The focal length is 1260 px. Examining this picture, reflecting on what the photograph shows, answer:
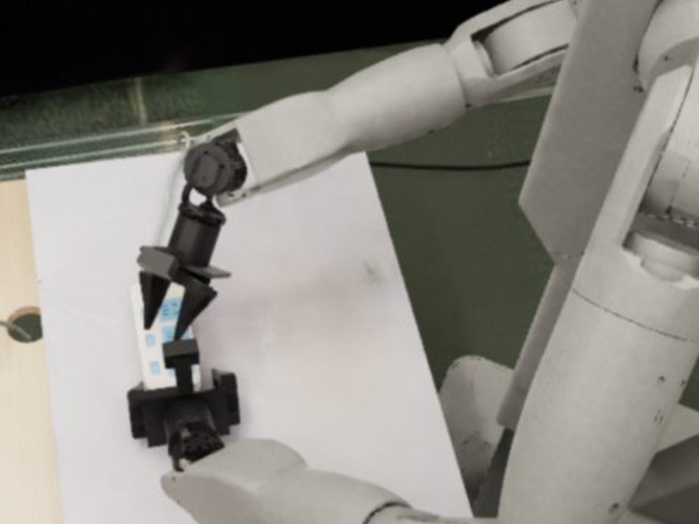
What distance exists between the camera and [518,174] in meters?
2.768

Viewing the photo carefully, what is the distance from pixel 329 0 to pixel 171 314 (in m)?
1.282

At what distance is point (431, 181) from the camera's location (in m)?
2.736

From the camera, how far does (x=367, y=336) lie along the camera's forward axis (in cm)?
170.8

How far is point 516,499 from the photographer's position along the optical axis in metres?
1.033

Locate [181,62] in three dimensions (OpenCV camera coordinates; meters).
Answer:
(-0.376, -0.446, 2.802)

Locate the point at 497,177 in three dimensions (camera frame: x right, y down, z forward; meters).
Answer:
(0.325, -0.186, 2.759)

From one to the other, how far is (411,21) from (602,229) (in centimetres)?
197.0

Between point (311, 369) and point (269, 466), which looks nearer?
point (269, 466)

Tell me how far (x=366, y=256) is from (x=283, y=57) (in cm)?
119.4

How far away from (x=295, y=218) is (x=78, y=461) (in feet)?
1.553

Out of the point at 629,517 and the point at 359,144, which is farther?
the point at 629,517

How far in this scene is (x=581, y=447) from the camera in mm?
995

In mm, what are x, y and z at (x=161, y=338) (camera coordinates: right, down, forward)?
(-246, 100, 1644)

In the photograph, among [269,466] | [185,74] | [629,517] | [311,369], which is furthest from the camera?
[185,74]

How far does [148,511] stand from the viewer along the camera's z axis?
153.9 centimetres

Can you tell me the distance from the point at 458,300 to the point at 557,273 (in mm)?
1171

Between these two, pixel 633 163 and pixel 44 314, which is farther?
pixel 44 314

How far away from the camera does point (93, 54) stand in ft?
8.902

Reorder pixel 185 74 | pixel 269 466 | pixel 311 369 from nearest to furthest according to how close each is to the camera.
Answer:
pixel 269 466 → pixel 311 369 → pixel 185 74

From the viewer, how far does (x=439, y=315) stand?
2539 millimetres

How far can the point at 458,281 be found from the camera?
259.1 centimetres

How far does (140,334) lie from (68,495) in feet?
0.748
